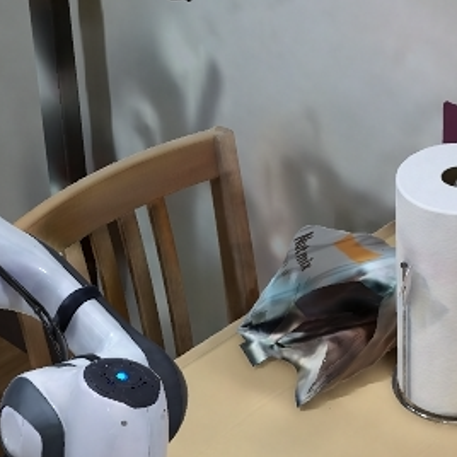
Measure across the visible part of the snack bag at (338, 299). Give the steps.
True span ~ 18.2 cm
Edges: (296, 368), (378, 237)
Apparent span = sqrt((378 - 296)**2 + (368 - 237)**2) = 155 px
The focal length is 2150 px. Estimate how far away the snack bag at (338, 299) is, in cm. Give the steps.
Distance = focal length * true span / apparent span = 2150 * 18.2 / 155 = 252.5 cm
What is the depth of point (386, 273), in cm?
248.1
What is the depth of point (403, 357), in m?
2.431
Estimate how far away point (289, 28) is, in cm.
290.5
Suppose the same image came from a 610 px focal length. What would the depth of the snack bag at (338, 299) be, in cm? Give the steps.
Distance = focal length * true span / apparent span = 610 * 18.2 / 155 = 71.6 cm
